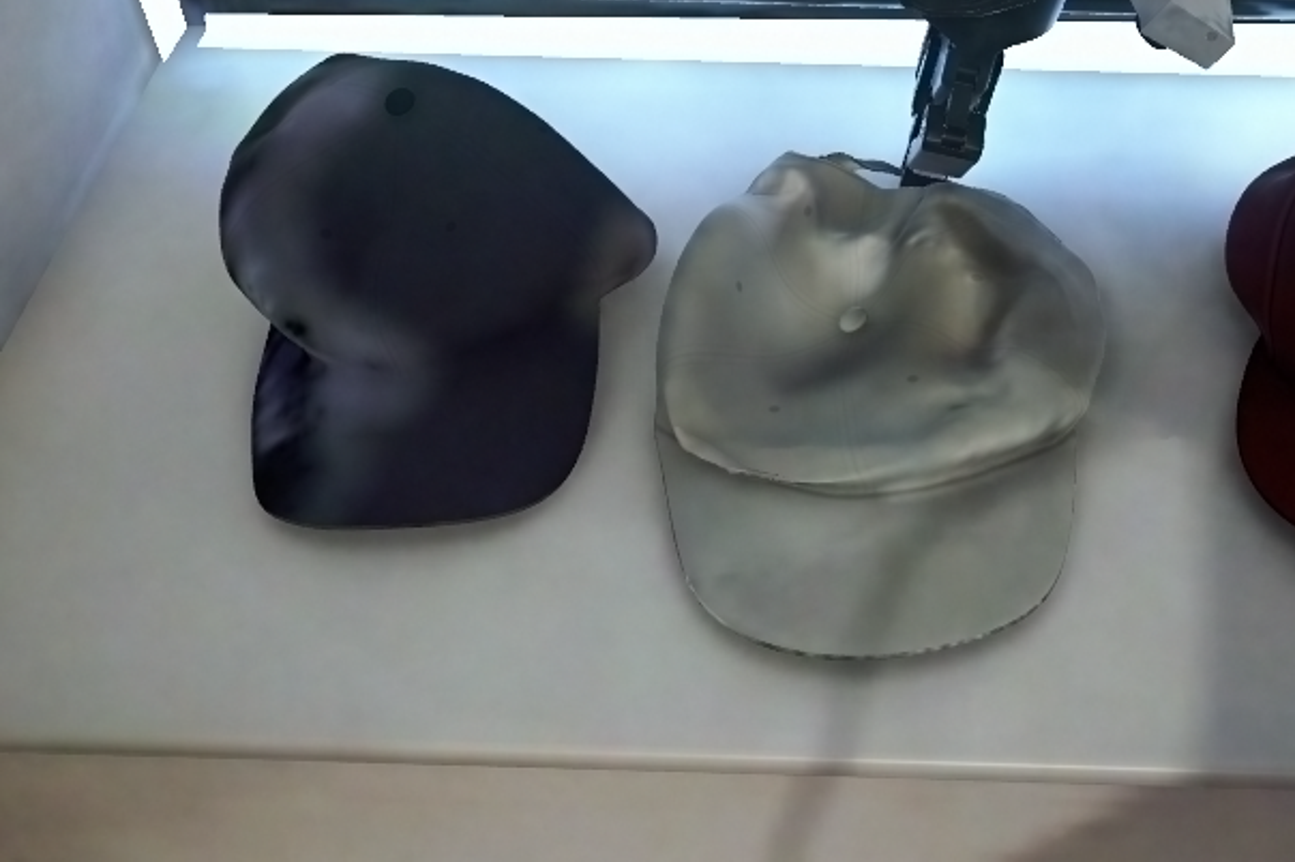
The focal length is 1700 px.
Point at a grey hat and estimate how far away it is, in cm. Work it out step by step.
Position in the image: (918, 408)
Endpoints: (656, 373), (1076, 451)
Span in pixels = sqrt((1076 - 656)**2 + (451 - 373)**2) = 427 px
Actual span ~ 18.4 cm
Depth = focal length * actual span / span in pixels = 1700 * 18.4 / 427 = 73.3 cm
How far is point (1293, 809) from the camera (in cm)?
66.7
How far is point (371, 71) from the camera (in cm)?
79.3
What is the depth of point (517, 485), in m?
0.722
